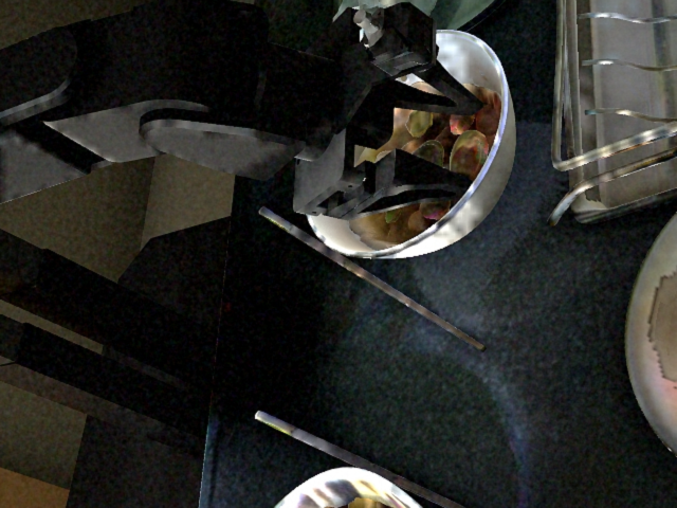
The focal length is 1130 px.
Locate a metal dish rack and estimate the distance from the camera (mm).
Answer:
(586, 157), 573 mm

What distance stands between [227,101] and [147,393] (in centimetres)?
89.0

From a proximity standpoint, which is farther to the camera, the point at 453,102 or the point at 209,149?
the point at 453,102

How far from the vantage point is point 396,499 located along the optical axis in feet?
1.954

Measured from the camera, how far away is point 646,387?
1.712ft

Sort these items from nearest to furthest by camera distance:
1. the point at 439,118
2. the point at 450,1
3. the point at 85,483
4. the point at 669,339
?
the point at 669,339
the point at 439,118
the point at 450,1
the point at 85,483

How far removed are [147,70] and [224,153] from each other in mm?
60

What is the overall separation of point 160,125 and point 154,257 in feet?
4.121

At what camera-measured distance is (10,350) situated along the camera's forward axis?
1.275 meters

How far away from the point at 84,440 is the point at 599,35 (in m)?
1.248

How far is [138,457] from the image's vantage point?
1.630 metres

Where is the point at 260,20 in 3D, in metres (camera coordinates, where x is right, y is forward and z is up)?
(-0.041, 0.592, 0.122)

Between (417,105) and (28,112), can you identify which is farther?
(417,105)

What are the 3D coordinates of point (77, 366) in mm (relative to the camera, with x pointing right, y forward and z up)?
(-308, 1339, -133)

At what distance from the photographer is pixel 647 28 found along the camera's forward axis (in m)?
0.667

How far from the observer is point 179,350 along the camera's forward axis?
4.807 feet

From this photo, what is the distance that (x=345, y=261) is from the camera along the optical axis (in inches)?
29.48

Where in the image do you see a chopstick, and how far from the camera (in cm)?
[412,487], 63.8 cm

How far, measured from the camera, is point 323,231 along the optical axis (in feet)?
2.273
